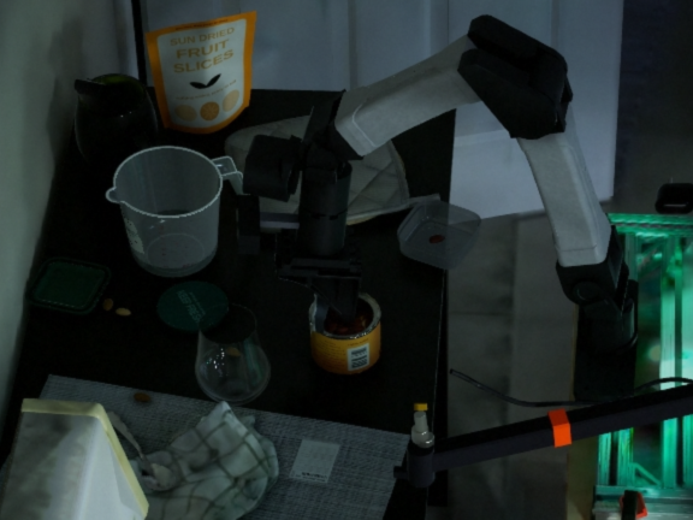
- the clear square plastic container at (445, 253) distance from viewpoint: 3.57 m
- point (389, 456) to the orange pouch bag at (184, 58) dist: 0.65 m
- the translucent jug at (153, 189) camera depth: 3.58 m
